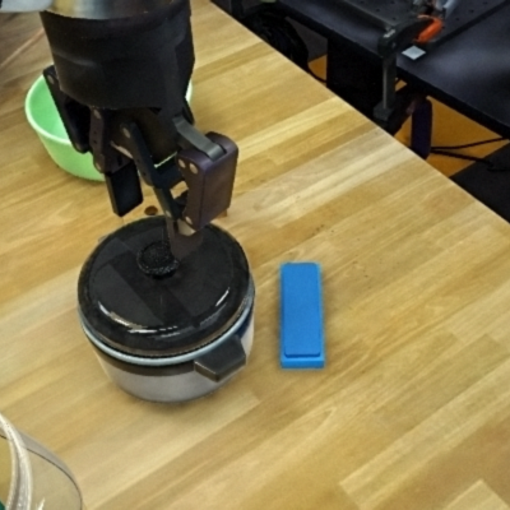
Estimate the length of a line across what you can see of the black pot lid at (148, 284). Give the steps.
Real size: about 12.0 cm
Endpoints: (79, 273), (247, 300)
Size in the image = sqrt((247 - 79)^2 + (300 - 273)^2) = 170 px
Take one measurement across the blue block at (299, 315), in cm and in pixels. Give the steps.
Real size: about 3.2 cm
Endpoints: (280, 315), (322, 315)
Size in the image = 322 - 280 = 42 px
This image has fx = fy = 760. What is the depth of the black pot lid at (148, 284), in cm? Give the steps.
Depth = focal length * real size / size in the image = 760 * 12.0 / 170 = 53.6 cm
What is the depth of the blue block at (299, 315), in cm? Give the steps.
Depth = focal length * real size / size in the image = 760 * 3.2 / 42 = 57.9 cm
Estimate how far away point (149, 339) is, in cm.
49.6
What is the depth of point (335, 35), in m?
0.877
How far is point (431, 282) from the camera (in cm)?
61.7
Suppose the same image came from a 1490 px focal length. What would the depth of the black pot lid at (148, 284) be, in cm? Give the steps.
Depth = focal length * real size / size in the image = 1490 * 12.0 / 170 = 105.2 cm
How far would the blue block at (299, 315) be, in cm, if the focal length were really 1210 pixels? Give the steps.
Depth = focal length * real size / size in the image = 1210 * 3.2 / 42 = 92.2 cm
